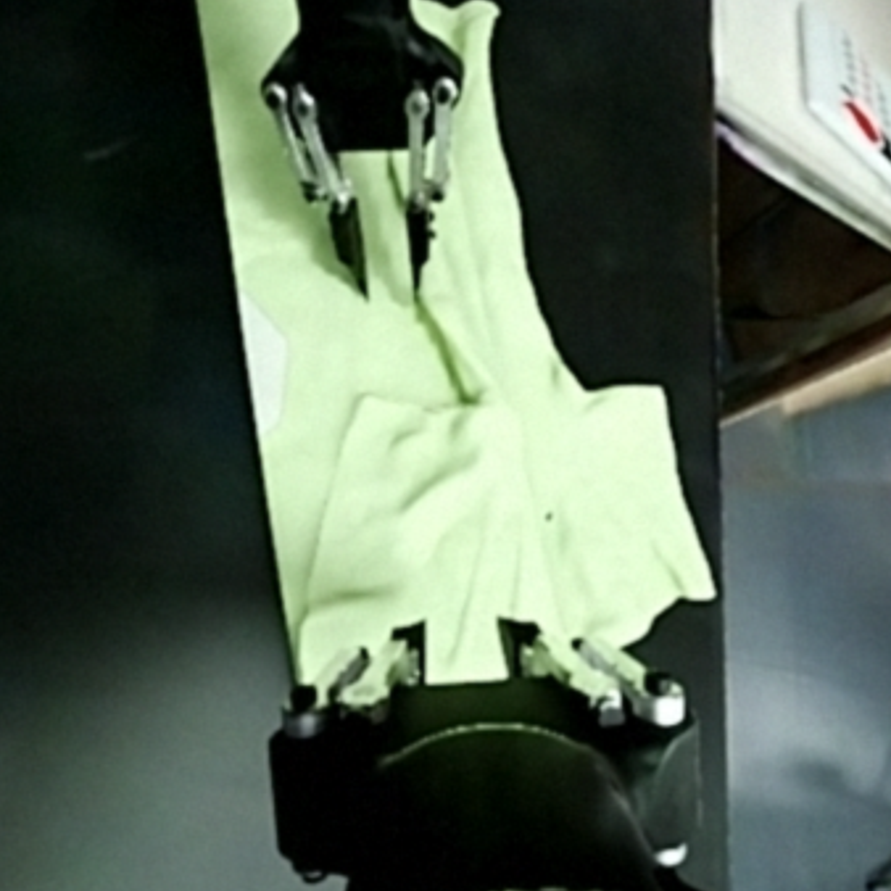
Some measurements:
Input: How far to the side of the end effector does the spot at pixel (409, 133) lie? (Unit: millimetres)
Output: 23 mm to the left.
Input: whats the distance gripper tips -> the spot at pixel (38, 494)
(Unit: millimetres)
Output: About 209 mm.
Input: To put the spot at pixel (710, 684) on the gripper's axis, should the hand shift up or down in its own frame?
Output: Down.
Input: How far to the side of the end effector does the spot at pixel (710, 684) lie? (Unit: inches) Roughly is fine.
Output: 7 in to the right.
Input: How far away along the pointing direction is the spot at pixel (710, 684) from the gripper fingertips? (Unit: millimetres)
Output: About 159 mm.
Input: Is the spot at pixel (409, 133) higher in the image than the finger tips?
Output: Yes.
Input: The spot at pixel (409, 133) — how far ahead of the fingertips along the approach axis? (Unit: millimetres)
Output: About 33 mm.
